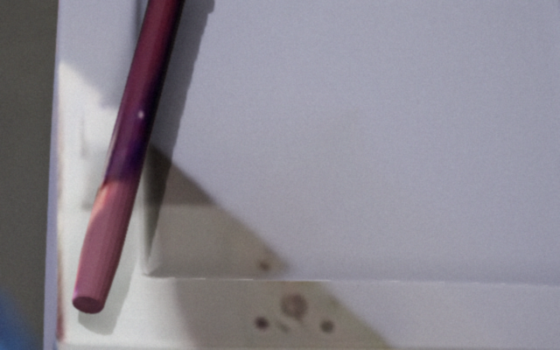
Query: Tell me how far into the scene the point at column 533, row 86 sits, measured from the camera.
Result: 65.1 cm.
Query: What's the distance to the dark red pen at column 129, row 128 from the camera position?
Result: 59.9 cm.
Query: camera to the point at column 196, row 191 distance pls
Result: 61.0 cm.
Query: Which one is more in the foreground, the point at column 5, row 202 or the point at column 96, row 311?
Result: The point at column 96, row 311.
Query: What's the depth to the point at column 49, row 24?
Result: 76.2 cm.
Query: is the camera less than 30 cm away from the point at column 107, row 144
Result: Nope.
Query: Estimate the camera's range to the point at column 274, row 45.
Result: 64.3 cm.
